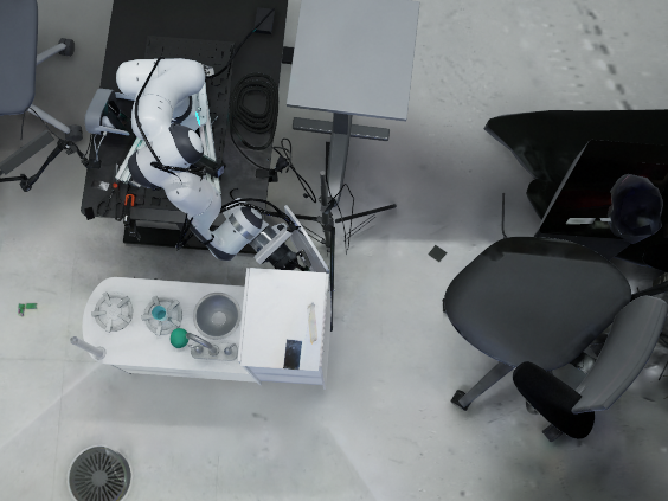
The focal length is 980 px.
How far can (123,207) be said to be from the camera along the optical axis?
3226 mm

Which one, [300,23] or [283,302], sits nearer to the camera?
[283,302]

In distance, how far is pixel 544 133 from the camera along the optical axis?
12.590 feet

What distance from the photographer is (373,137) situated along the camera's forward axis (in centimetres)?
400.8

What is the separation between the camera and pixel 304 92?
11.123 ft

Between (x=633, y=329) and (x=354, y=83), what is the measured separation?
4.107 feet

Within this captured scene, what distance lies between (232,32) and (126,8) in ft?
1.239

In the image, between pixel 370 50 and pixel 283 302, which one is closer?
pixel 283 302

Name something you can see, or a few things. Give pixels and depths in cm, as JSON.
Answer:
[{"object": "grey chair", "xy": [502, 310], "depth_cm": 337.5}, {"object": "grey sink bowl", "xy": [223, 307], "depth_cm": 347.4}]

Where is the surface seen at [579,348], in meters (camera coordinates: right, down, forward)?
(0.847, 0.339, 3.352)

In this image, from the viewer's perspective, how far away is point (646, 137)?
383.2 cm

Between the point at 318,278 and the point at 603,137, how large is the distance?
1.460m

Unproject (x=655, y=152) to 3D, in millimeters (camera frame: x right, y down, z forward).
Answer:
(1189, -363, 3573)

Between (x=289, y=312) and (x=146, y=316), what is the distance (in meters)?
0.618

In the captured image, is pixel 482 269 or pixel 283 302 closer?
pixel 283 302

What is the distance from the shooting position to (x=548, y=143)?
383.0 centimetres

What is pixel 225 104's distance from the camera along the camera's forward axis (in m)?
3.308

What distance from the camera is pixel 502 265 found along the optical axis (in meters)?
3.410
